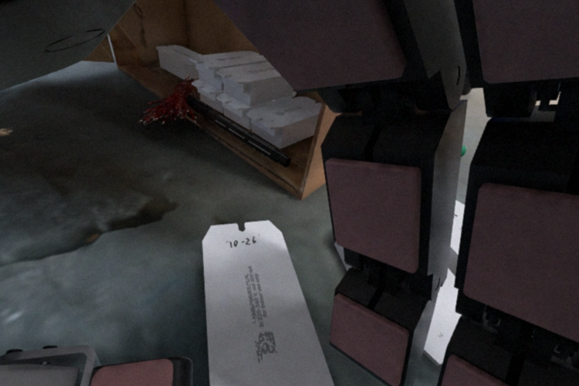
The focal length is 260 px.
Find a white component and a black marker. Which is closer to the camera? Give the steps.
White component: at (260, 363), depth ≈ 8.7 cm
Black marker: at (252, 142), depth ≈ 22.1 cm
Depths: 8.7 < 22.1
Answer: white component
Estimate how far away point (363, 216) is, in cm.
6.9
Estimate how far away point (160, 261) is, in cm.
13.8
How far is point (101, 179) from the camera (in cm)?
18.0
